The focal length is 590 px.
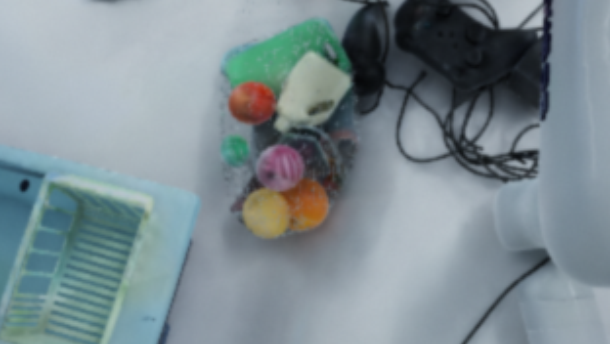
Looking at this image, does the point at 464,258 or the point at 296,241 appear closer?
the point at 464,258

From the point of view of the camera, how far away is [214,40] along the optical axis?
75.4 centimetres

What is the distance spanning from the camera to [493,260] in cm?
61.5

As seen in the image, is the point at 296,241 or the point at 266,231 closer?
the point at 266,231

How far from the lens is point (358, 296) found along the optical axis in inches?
25.14

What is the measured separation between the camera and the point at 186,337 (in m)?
0.671

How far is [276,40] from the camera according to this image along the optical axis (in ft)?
2.142

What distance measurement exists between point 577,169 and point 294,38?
1.461 feet

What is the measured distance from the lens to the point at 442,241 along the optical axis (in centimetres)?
63.2

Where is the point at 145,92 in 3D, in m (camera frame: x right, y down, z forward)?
(-0.194, -0.096, 0.757)

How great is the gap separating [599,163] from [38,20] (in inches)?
30.08

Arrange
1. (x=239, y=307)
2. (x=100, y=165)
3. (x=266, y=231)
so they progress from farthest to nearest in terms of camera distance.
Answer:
(x=100, y=165), (x=239, y=307), (x=266, y=231)

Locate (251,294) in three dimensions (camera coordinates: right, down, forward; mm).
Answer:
(-59, 139, 666)

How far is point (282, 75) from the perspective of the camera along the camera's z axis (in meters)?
0.652

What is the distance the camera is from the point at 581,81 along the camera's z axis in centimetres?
26.7

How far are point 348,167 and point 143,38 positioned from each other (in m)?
0.316

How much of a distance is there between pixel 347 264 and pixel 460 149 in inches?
7.03

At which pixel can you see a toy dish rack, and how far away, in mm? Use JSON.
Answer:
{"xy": [28, 335], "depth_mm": 638}
